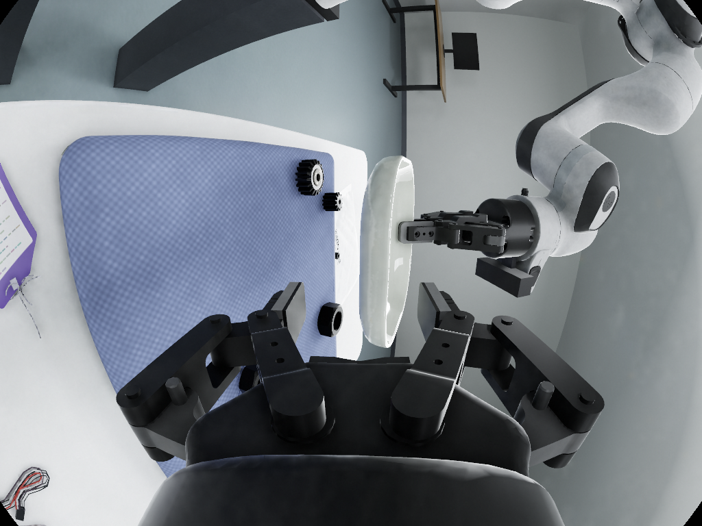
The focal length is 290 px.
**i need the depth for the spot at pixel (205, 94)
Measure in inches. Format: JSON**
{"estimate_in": 37.4}

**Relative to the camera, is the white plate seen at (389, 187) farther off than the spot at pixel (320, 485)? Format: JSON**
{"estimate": true}

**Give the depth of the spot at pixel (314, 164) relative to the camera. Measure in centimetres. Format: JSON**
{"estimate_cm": 38.3}

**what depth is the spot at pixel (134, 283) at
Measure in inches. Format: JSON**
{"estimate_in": 7.2}

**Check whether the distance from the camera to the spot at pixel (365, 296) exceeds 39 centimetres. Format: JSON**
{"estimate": false}

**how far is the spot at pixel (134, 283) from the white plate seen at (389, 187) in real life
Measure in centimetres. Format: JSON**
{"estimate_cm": 19.8}

